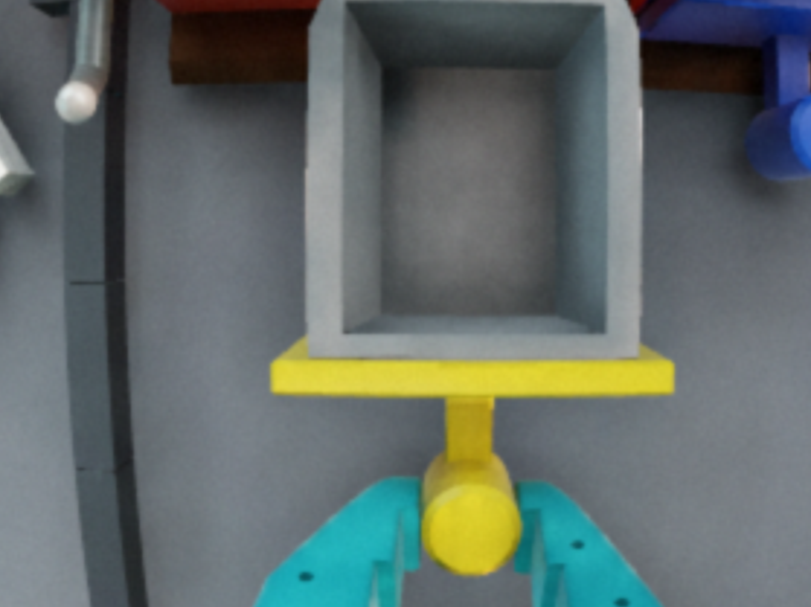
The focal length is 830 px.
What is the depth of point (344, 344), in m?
0.093
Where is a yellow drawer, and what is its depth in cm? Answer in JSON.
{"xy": [428, 111], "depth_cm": 11.2}
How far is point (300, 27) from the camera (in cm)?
13.0
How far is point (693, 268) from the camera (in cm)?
13.8
